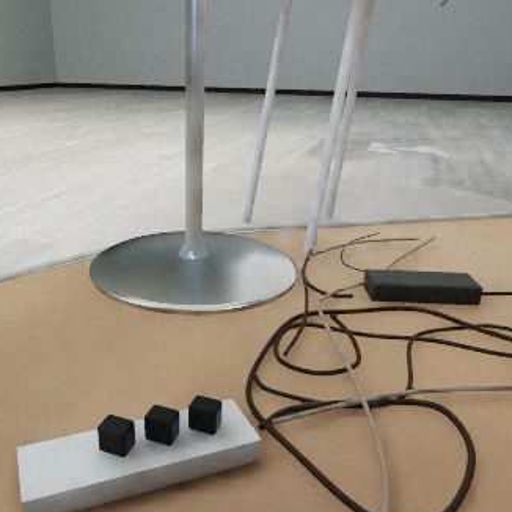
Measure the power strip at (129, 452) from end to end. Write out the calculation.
True span ≈ 22.8 cm
Edge pixels: (20, 483), (247, 420)
Apparent span = √((247 − 20)² + (483 − 420)²) = 236 px
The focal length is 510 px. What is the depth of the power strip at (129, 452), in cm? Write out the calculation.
Depth = focal length × true span ÷ apparent span = 510 × 22.8 ÷ 236 = 49.3 cm
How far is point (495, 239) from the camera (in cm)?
117.0
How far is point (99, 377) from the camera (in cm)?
65.6
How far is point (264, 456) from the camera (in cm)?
52.9
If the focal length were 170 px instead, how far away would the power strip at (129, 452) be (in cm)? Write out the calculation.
Depth = focal length × true span ÷ apparent span = 170 × 22.8 ÷ 236 = 16.4 cm
